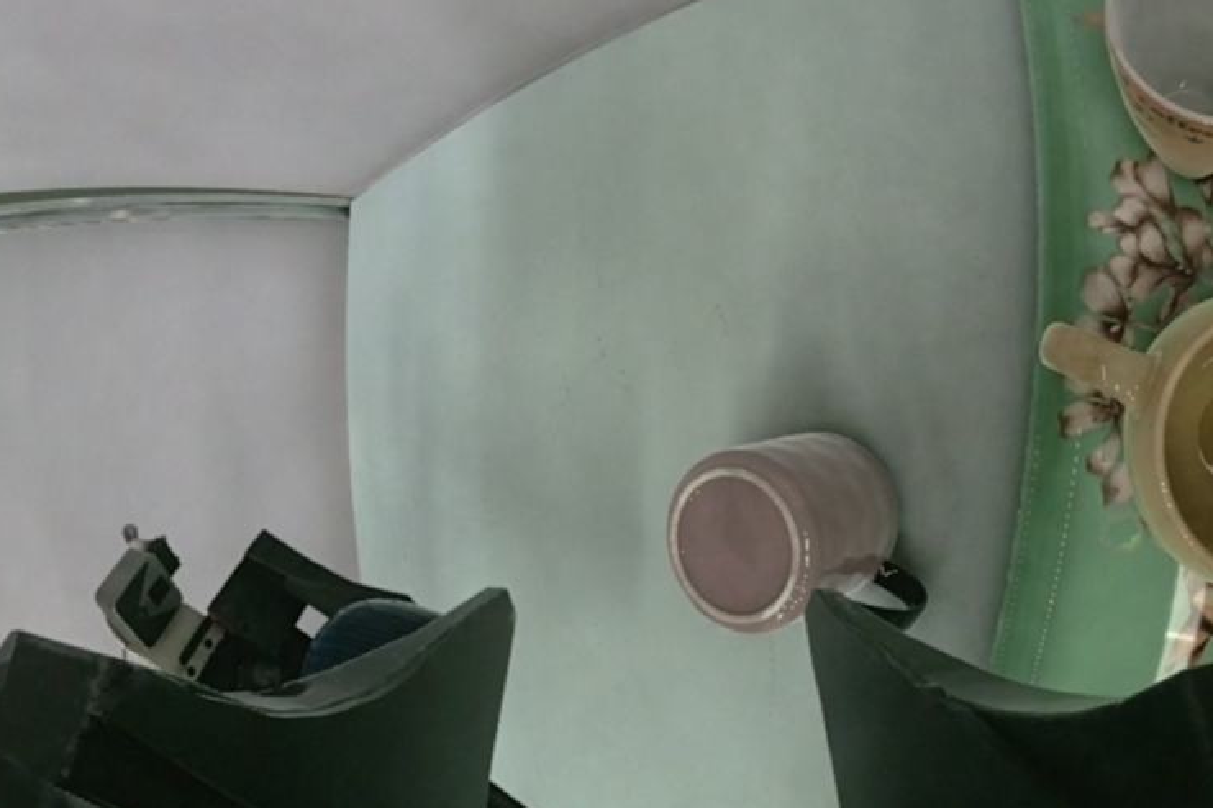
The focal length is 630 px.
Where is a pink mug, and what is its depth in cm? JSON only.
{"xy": [779, 492], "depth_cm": 25.2}
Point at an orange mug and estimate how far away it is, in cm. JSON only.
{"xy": [1185, 27], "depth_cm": 13.4}
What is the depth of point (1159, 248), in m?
0.196
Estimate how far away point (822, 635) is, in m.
0.135
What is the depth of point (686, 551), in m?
0.292
